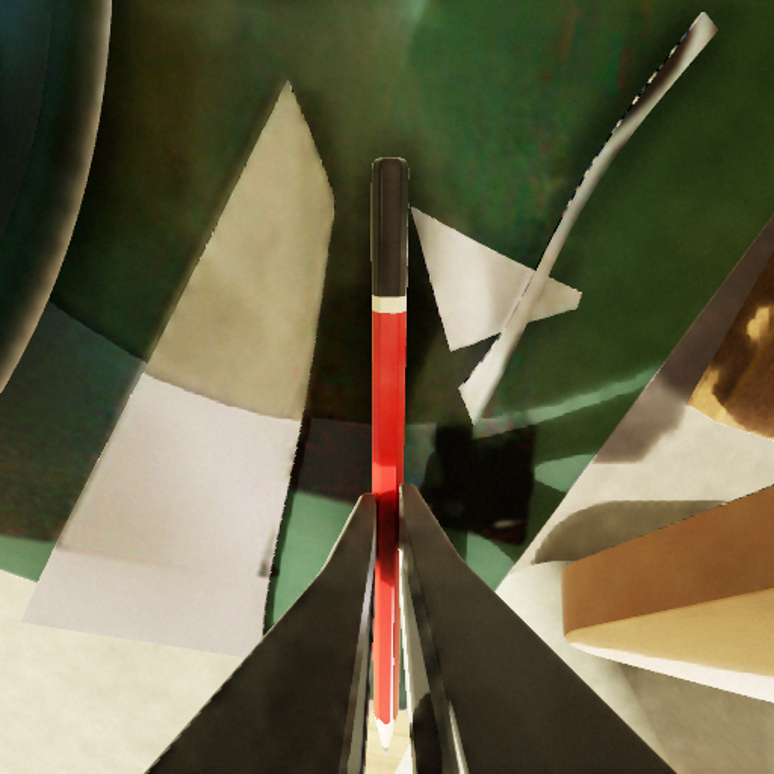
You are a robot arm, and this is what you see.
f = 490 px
Prompt: How far must the fingertips go to be at the white paper scrap at pixel (479, 286), in cm? A rough figure will do.
Response: Estimated at 6cm.

Prompt: What is the depth value of the long paper offcut at pixel (189, 516), in cm? A rough figure will do.
Response: 13cm or so.

Prompt: Is the long paper offcut at pixel (189, 516) on the gripper's right or left side?
Response: Should be left.

